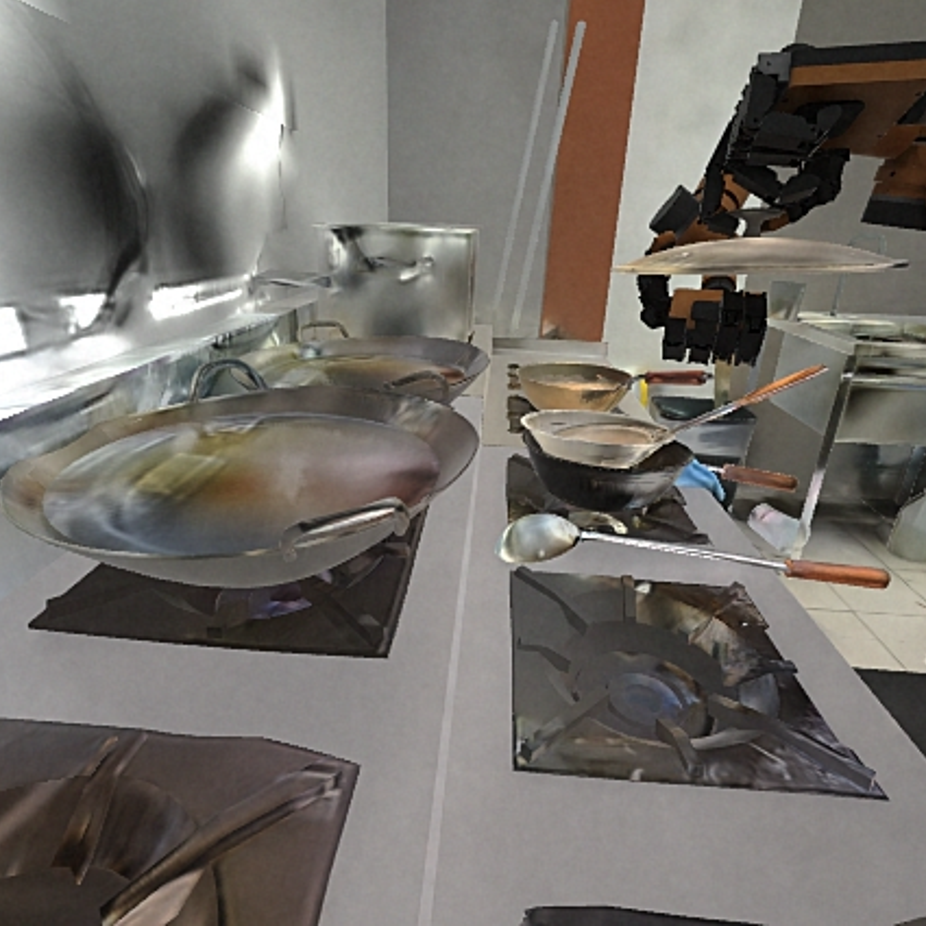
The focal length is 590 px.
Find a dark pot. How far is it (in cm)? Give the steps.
Location: (582, 493)
Opposite edges: (534, 468), (677, 479)
Size in the image = sqrt((677 - 534)^2 + (479 - 468)^2) = 143 px
Actual size ≈ 21.5 cm
Distance = focal length * actual size / size in the image = 590 * 21.5 / 143 = 88.7 cm
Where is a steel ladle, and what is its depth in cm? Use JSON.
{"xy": [534, 530], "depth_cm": 78.9}
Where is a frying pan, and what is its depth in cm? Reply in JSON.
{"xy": [585, 391], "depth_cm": 128.1}
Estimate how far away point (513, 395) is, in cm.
156.9
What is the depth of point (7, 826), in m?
0.33
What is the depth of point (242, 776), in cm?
34.1
